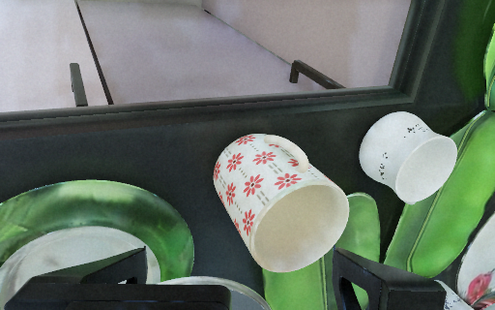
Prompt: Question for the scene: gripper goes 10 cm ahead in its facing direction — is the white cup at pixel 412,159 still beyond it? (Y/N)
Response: Y

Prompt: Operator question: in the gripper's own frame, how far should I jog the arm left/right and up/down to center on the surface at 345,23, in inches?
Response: right by 5.2; up by 4.9

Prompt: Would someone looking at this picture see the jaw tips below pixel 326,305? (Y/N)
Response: N

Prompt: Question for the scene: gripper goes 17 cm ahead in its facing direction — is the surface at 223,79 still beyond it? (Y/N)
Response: Y

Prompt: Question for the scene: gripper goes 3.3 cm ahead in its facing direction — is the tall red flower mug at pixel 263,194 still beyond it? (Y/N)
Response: Y

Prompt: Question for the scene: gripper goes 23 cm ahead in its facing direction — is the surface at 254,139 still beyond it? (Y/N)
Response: N

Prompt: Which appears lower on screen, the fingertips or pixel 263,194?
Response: the fingertips

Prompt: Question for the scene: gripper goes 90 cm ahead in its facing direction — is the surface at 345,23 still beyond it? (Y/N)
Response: N

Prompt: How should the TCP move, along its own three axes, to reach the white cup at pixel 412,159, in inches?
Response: right by 7.0; down by 0.6; forward by 9.1

